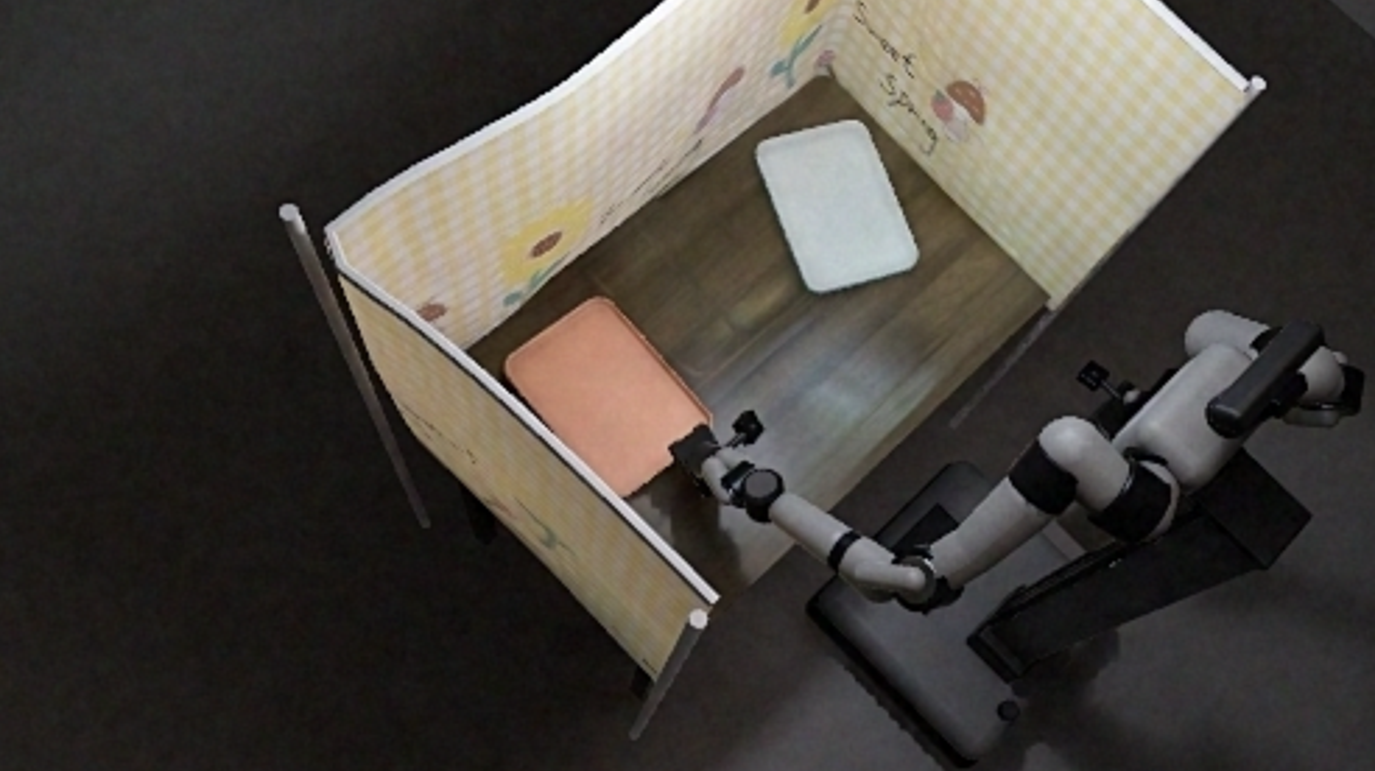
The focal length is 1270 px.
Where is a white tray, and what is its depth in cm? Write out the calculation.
Location: (834, 244)
Edges: (807, 128), (865, 279)
Span in pixels = sqrt((865 - 807)**2 + (279 - 128)**2) = 162 px
Actual span ~ 30.1 cm
Depth = focal length * actual span / span in pixels = 1270 * 30.1 / 162 = 236.0 cm
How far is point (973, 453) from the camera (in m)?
2.977
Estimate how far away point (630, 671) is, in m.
2.703
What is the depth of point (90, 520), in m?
2.620
